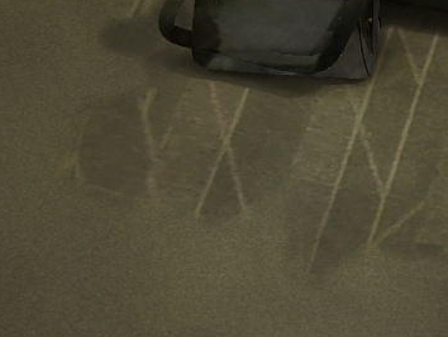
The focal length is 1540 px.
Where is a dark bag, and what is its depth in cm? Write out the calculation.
Pixel: (337, 29)
Opposite edges: (164, 3), (378, 14)
Size in pixels = sqrt((378 - 164)^2 + (14 - 3)^2) = 214 px
True size ≈ 47.0 cm
Distance = focal length * true size / size in pixels = 1540 * 47.0 / 214 = 338.2 cm
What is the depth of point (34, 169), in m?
3.345
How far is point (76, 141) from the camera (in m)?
3.386
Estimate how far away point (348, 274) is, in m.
3.135
